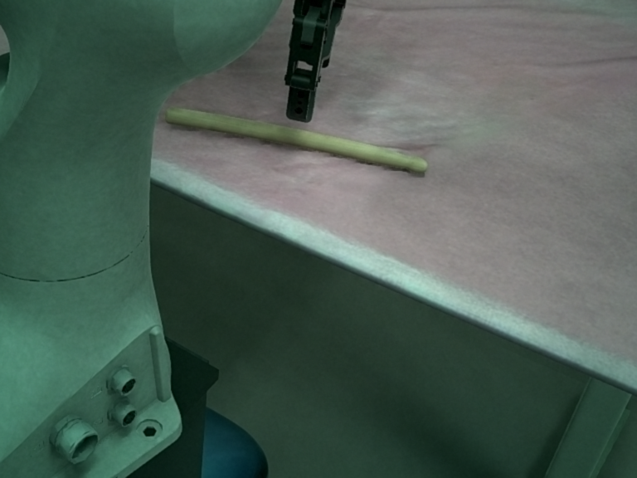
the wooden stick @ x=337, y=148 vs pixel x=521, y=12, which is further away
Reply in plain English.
Pixel x=521, y=12 is further.
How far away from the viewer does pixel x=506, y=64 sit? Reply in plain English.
Estimated at 1063 mm.
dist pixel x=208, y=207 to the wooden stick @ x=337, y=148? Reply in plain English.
roughly 132 mm
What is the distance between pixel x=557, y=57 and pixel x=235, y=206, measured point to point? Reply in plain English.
It comes to 446 mm.
